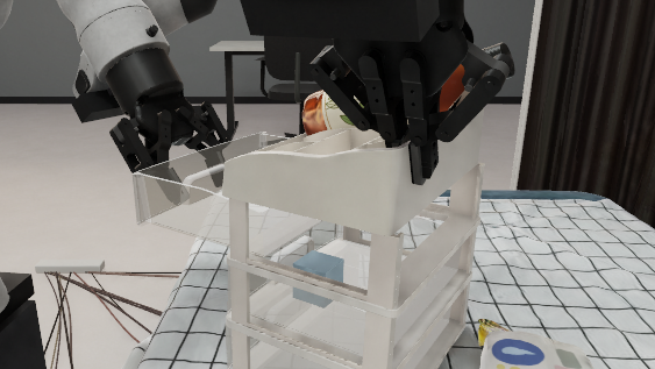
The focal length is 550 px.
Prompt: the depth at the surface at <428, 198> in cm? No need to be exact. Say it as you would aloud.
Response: forty-three centimetres

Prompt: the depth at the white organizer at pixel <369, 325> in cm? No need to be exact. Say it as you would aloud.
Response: forty centimetres

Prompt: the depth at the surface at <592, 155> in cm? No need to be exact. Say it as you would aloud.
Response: one hundred nineteen centimetres

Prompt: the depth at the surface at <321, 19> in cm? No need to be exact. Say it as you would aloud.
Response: twenty-five centimetres

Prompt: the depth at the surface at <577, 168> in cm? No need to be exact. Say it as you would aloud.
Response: one hundred twenty-two centimetres

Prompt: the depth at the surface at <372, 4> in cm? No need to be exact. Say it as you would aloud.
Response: twenty-three centimetres

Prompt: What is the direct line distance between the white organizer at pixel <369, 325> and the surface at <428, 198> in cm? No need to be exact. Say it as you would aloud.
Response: eleven centimetres

